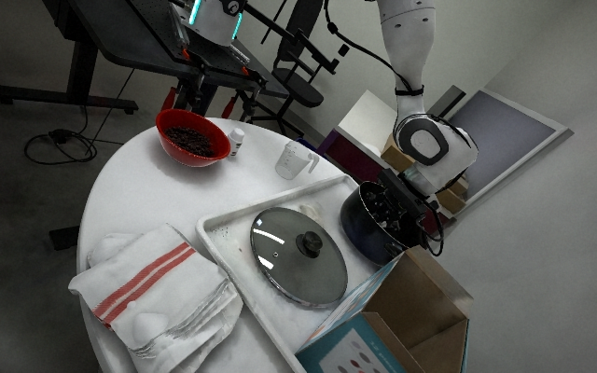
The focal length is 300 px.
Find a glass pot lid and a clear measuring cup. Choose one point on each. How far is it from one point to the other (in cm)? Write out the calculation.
Glass pot lid: pixel (314, 262), depth ≈ 61.7 cm
Clear measuring cup: pixel (298, 160), depth ≈ 79.8 cm
Offset across the image ≈ 22.6 cm
Depth offset = 79.8 - 61.7 = 18.1 cm
Distance = sqrt(offset across the image^2 + depth offset^2) = sqrt(22.6^2 + 18.1^2) = 29.0 cm
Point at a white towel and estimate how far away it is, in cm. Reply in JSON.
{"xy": [181, 286], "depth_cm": 40.4}
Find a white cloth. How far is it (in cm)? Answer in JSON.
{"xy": [167, 352], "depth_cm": 34.3}
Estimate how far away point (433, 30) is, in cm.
62.3
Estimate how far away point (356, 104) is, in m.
2.084
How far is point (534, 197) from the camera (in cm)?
117.0
